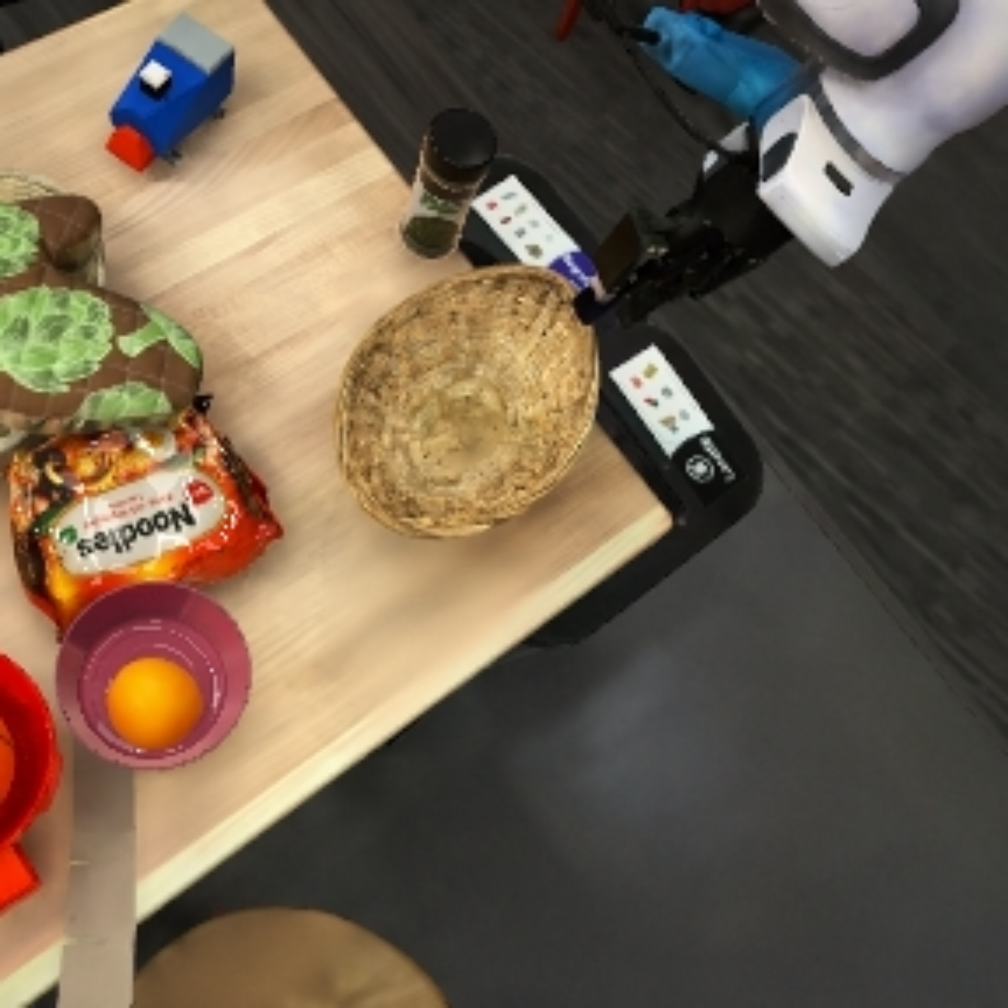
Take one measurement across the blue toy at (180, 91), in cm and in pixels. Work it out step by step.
Real span ≈ 11.8 cm
Edges: (130, 167), (218, 35)
Apparent span = √((218 - 130)² + (167 - 35)²) = 159 px
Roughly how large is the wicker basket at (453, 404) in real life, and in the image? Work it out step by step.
Real span ≈ 20.5 cm
Edges: (336, 456), (597, 352)
Apparent span = √((597 - 336)² + (456 - 352)²) = 281 px
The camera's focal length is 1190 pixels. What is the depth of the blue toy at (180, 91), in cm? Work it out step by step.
Depth = focal length × real span / apparent span = 1190 × 11.8 / 159 = 88.3 cm
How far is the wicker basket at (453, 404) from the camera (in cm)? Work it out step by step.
Depth = focal length × real span / apparent span = 1190 × 20.5 / 281 = 86.8 cm
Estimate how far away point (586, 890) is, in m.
1.784
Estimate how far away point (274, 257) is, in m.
0.902
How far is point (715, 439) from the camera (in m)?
1.458
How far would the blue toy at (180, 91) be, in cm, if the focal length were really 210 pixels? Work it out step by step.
Depth = focal length × real span / apparent span = 210 × 11.8 / 159 = 15.6 cm
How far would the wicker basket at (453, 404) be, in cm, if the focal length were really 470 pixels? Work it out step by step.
Depth = focal length × real span / apparent span = 470 × 20.5 / 281 = 34.3 cm
